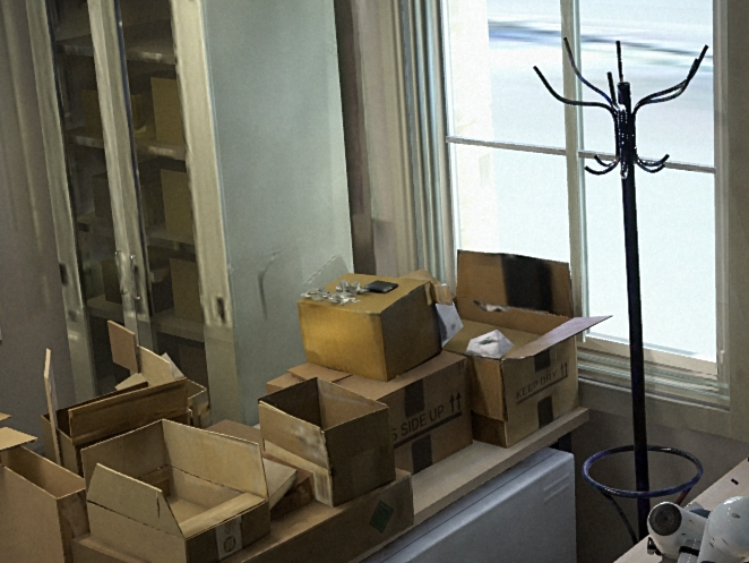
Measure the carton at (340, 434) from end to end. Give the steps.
Actual span ≈ 29.1 cm
Edge pixels: (280, 458), (390, 416)
Apparent span = √((390 - 280)² + (458 - 416)²) = 118 px
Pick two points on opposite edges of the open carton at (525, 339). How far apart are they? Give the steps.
Actual span ≈ 56.2 cm
Edge pixels: (508, 448), (538, 258)
Apparent span = √((538 - 508)² + (448 - 258)²) = 192 px
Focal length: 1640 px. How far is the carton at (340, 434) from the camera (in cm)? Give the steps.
Depth = focal length × actual span / apparent span = 1640 × 29.1 / 118 = 404.4 cm
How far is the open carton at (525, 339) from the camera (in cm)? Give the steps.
Depth = focal length × actual span / apparent span = 1640 × 56.2 / 192 = 480.0 cm
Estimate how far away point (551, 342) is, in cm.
441.6
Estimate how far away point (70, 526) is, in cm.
377.8
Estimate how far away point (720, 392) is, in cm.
448.8
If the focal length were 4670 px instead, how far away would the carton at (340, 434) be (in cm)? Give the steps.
Depth = focal length × actual span / apparent span = 4670 × 29.1 / 118 = 1151.7 cm
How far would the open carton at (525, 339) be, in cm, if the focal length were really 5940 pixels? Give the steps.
Depth = focal length × actual span / apparent span = 5940 × 56.2 / 192 = 1738.7 cm
